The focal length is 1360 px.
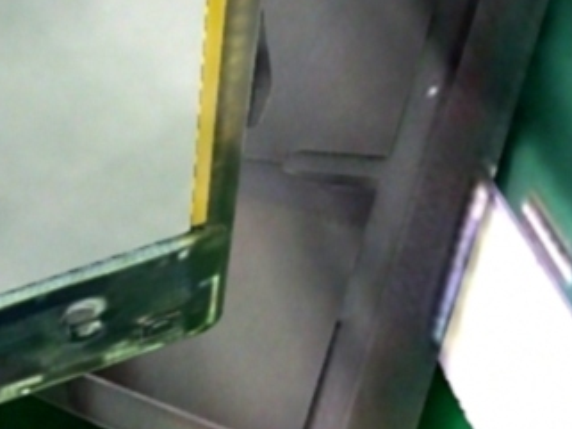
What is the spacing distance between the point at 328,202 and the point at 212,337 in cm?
6.6

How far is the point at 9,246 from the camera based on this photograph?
0.226 meters

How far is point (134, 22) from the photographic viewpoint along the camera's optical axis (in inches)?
7.49

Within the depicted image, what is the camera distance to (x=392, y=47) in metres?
0.437

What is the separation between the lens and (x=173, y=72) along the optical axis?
204 mm

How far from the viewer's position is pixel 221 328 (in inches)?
18.17

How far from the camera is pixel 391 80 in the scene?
1.418ft

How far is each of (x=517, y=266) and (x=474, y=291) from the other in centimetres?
1.7

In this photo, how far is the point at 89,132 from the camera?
0.683ft

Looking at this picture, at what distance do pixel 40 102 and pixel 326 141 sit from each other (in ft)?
0.844

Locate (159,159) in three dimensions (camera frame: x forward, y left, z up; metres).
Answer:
(0.223, 0.021, 0.009)

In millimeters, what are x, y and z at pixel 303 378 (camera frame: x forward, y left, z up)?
(419, -6, -51)

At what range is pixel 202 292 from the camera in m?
0.273

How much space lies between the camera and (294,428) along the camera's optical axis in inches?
16.32

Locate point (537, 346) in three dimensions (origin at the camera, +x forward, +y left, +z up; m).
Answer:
(0.377, -0.069, -0.036)
